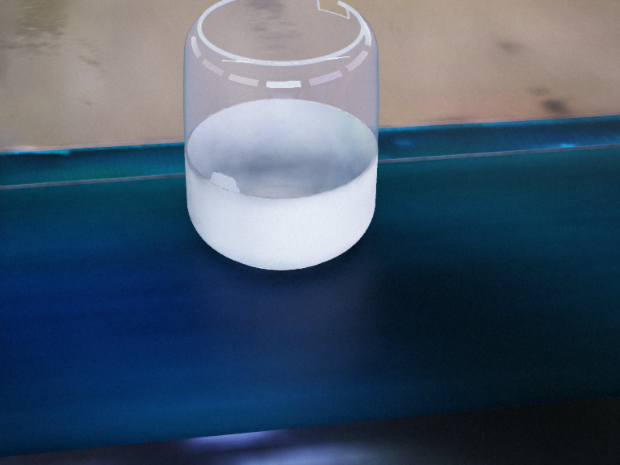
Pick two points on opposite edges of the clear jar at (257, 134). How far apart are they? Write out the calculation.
True size ≈ 15.8 cm
Edges: (184, 134), (377, 134)
Size in the image = 377 - 184 = 193 px
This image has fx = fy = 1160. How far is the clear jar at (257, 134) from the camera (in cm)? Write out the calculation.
Distance from the camera = focal length · true size / size in the image = 1160 · 15.8 / 193 = 95.0 cm
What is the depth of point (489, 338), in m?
0.917
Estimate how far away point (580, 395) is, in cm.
86.5
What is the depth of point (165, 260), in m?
0.995
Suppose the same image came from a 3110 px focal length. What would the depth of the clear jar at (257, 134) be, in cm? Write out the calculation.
Distance from the camera = focal length · true size / size in the image = 3110 · 15.8 / 193 = 254.6 cm
